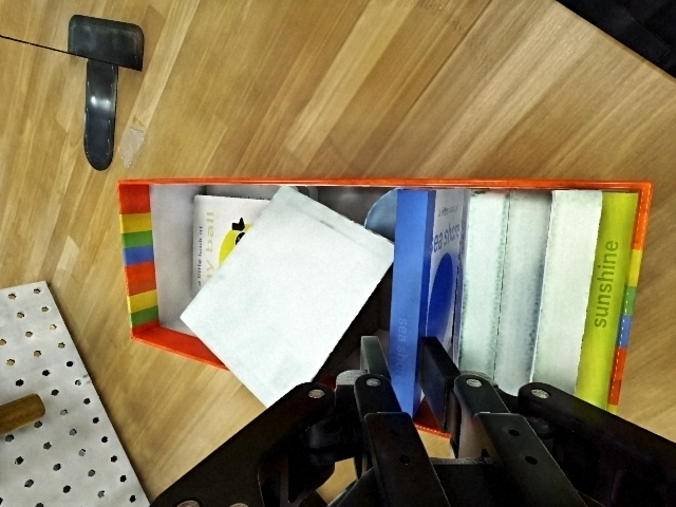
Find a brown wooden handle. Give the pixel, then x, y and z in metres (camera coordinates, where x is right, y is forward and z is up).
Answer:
(31, 407), at (-0.316, 0.385, -0.158)

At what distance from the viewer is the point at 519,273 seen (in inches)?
5.51

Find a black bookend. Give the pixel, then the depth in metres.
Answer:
(110,42), 0.355 metres

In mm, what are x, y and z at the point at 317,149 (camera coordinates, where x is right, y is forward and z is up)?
(-15, 271, 75)

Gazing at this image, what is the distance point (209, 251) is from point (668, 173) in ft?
0.904

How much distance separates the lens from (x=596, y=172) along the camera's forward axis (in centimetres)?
19.6

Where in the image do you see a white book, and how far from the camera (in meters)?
(267,319), 0.197 meters

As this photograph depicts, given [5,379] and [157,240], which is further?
[5,379]

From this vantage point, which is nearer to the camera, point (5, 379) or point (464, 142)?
point (464, 142)

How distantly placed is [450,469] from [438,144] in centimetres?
19.0

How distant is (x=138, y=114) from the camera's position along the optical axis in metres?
0.354

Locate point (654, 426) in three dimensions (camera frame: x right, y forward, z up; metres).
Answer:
(0.171, 0.202, -0.093)

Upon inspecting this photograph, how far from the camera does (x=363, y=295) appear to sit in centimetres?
18.4

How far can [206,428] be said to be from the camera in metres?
0.380

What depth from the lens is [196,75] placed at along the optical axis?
313 mm

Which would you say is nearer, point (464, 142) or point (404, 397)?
point (404, 397)

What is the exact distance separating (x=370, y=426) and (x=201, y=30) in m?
0.331

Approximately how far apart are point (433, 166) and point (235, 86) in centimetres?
17.3

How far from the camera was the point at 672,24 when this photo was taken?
0.709 m

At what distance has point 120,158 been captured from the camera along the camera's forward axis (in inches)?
14.85
